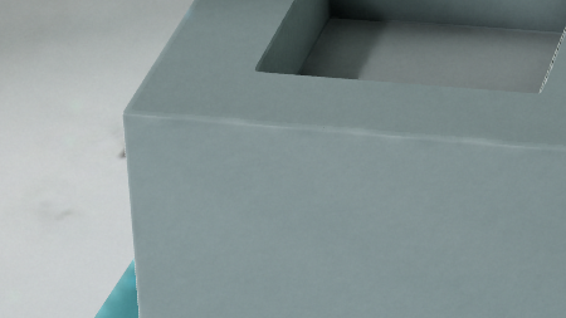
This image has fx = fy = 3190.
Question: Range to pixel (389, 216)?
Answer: 55.4 cm

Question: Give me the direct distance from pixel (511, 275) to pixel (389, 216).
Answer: 2.3 cm

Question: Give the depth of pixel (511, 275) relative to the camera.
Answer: 55.3 cm

